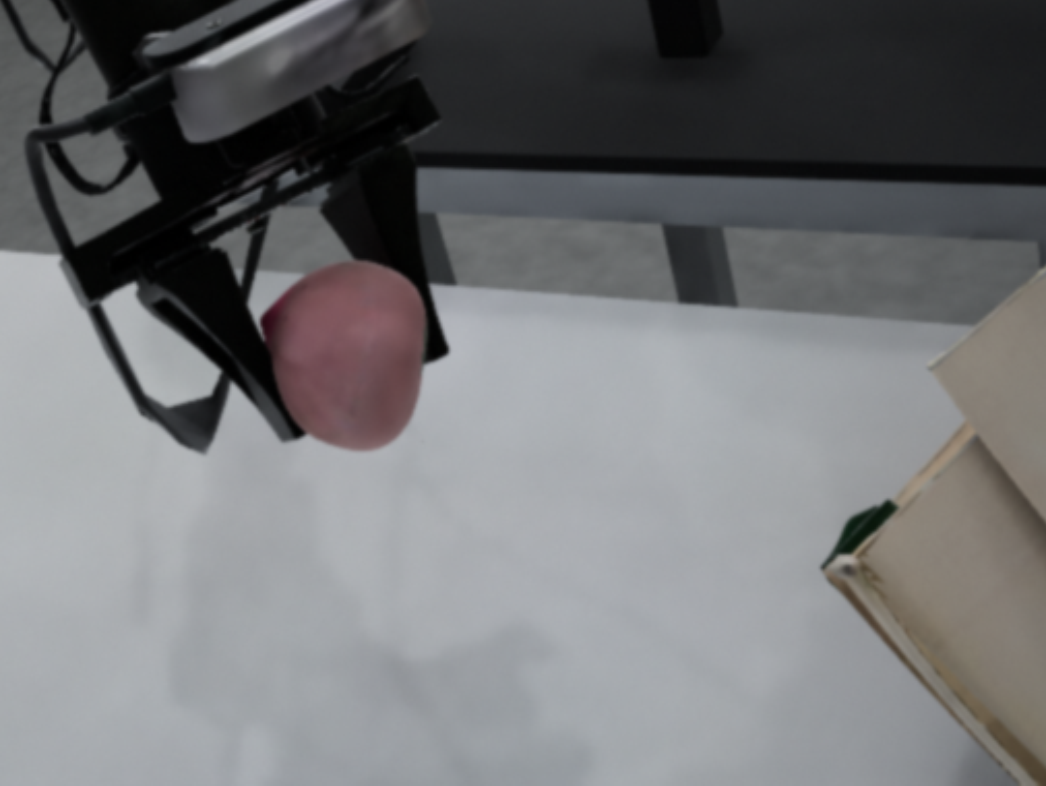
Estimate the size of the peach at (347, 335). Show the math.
Actual size: about 6.4 cm
Opposite edges: (327, 264), (379, 448)
Size in the image = sqrt((379 - 327)^2 + (448 - 264)^2) = 191 px
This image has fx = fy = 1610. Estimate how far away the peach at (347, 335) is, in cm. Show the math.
Depth = focal length * actual size / size in the image = 1610 * 6.4 / 191 = 53.9 cm
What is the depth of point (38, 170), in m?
0.498
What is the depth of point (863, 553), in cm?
44.5
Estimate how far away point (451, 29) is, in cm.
105.9
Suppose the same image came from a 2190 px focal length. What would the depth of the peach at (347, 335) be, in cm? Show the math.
Depth = focal length * actual size / size in the image = 2190 * 6.4 / 191 = 73.4 cm
